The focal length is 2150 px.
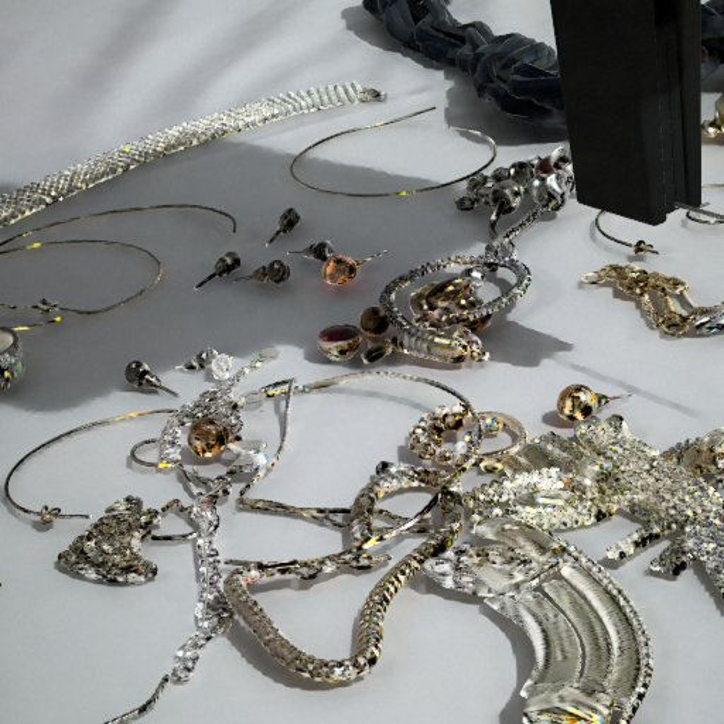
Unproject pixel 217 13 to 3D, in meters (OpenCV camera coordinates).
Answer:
(-0.053, -0.128, 0.792)

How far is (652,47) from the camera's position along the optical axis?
16.95 inches

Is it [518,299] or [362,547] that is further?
[518,299]

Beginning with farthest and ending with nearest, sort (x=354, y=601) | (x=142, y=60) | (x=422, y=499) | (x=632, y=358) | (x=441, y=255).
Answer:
1. (x=142, y=60)
2. (x=441, y=255)
3. (x=632, y=358)
4. (x=422, y=499)
5. (x=354, y=601)

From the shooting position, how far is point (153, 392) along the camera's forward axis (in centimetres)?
49.3

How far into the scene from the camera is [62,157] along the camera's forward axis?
65.7cm

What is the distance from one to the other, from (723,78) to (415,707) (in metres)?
0.34

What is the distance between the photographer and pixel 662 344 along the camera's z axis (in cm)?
48.6

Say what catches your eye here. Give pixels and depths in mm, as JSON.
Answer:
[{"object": "jewellery", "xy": [123, 523], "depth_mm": 425}, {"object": "rhinestone brooch", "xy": [528, 495], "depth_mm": 419}, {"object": "silver necklace", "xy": [229, 405], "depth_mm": 475}]

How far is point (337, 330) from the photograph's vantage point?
1.628 ft

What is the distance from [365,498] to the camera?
424 millimetres

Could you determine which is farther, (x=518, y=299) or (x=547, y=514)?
(x=518, y=299)

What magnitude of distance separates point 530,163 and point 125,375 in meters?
0.14

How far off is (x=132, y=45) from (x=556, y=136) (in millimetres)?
202

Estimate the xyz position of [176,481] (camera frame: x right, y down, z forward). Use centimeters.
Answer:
(-3.9, 2.5, 45.1)

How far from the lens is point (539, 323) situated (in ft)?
1.66

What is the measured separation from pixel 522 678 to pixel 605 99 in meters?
0.13

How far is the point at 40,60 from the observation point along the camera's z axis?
76.1cm
